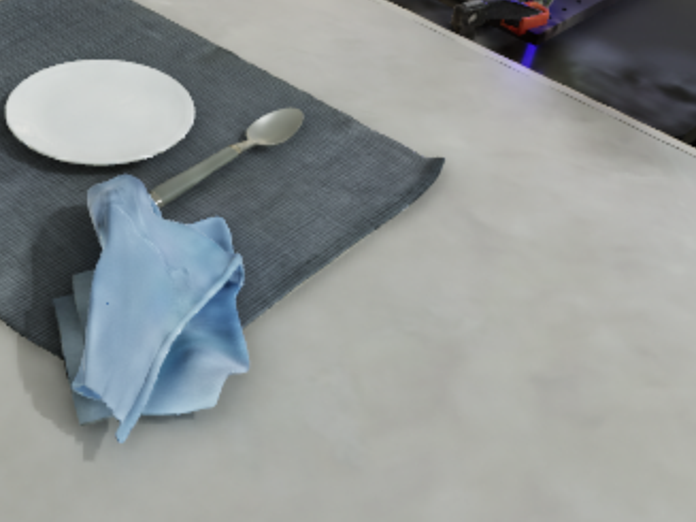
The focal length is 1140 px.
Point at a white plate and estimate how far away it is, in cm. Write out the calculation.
Pixel: (137, 109)
Edges: (4, 111), (193, 111)
Size in the image = 193 - 4 = 189 px
Real size ~ 14.0 cm
Distance from the camera = focal length * real size / size in the image = 1140 * 14.0 / 189 = 84.4 cm
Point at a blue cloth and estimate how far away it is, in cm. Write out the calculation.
Pixel: (162, 271)
Edges: (57, 321), (242, 284)
Size in the image = sqrt((242 - 57)**2 + (321 - 284)**2) = 189 px
Real size ~ 11.4 cm
Distance from the camera = focal length * real size / size in the image = 1140 * 11.4 / 189 = 68.8 cm
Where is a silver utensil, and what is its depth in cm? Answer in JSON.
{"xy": [260, 131], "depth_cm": 85.3}
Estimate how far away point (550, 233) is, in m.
0.78
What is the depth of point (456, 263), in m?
0.75
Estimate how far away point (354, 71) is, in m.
0.95
